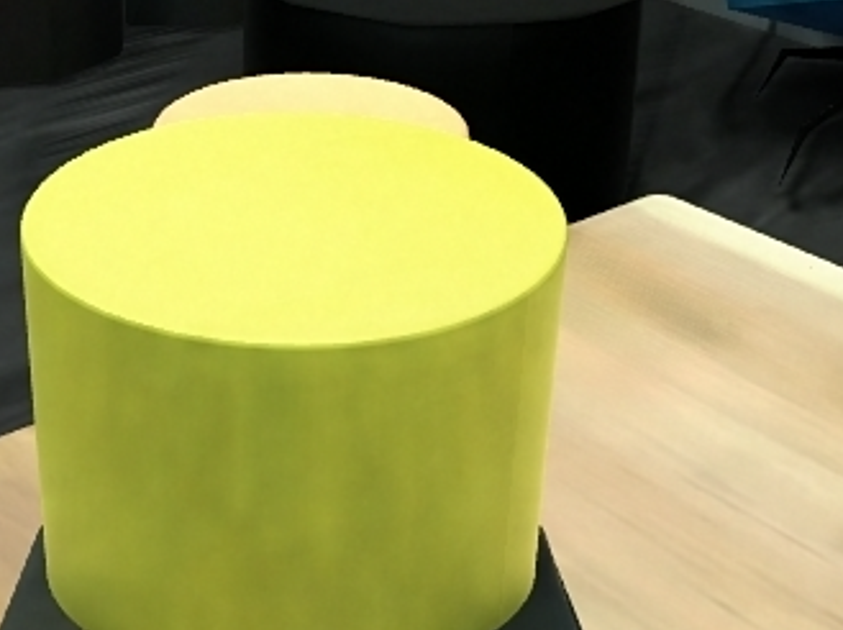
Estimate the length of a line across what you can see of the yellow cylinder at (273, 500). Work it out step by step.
True size ~ 3.5 cm
Opposite edges: (40, 500), (540, 500)
Size in pixels = 540 - 40 = 500 px
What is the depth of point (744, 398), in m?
0.438
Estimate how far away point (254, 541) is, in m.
0.106
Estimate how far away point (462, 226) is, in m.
0.114
